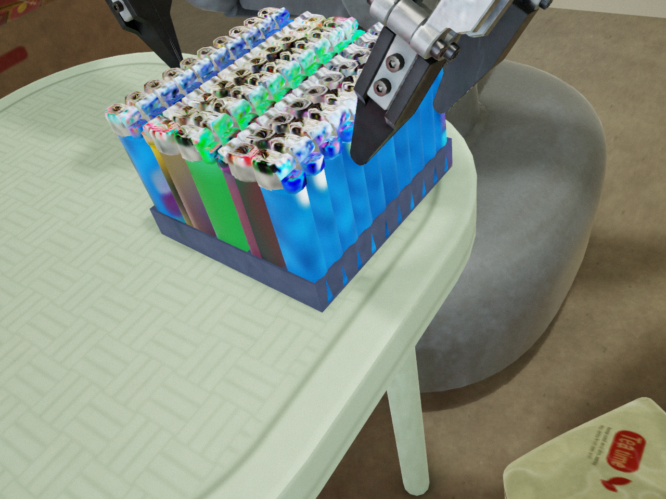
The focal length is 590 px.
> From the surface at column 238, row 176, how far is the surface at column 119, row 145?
0.214 m.
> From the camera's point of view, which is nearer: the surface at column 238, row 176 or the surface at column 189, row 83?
The surface at column 238, row 176.
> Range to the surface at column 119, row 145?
0.428 m.
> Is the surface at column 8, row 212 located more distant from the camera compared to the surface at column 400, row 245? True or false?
True.
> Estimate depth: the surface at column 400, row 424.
0.601 m.
